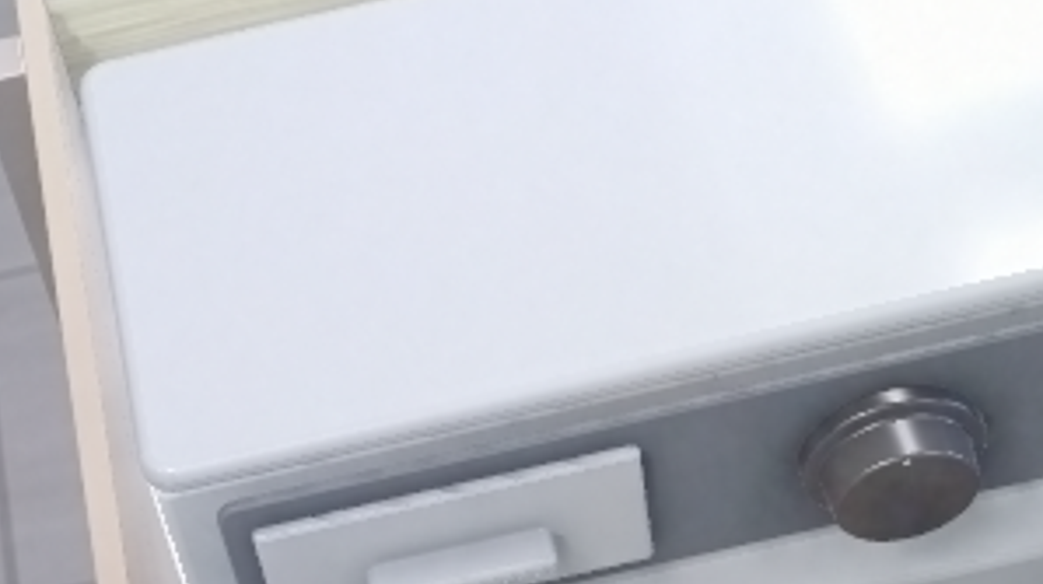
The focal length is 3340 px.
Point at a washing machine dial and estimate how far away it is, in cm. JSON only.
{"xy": [859, 456], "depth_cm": 84.8}
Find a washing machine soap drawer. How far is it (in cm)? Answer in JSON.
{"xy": [526, 526], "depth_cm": 86.3}
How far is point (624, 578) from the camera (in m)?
0.902
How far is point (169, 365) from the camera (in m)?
0.849
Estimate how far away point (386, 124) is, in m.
0.887
